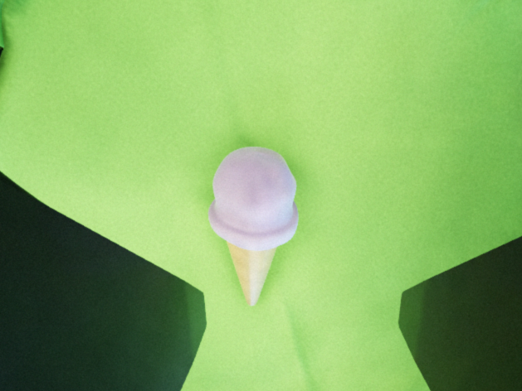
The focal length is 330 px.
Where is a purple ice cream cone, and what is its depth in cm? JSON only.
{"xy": [246, 196], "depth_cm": 12.6}
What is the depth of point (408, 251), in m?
0.18
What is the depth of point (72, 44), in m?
0.15
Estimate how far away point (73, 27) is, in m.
0.14
